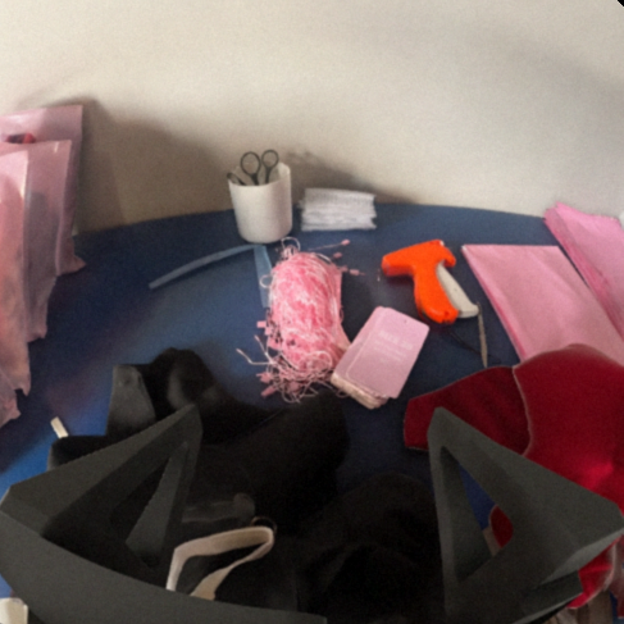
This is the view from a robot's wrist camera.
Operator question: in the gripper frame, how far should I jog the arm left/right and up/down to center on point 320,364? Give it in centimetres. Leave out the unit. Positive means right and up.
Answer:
(0.3, -7.9)
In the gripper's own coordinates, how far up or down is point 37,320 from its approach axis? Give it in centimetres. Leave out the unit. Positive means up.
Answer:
-5.6
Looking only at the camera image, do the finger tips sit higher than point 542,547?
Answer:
yes
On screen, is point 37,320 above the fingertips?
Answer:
yes
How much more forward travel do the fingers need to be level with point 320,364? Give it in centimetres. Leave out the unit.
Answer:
15.7
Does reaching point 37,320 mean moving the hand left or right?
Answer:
left
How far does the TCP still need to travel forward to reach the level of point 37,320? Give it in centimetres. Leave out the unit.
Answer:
17.7
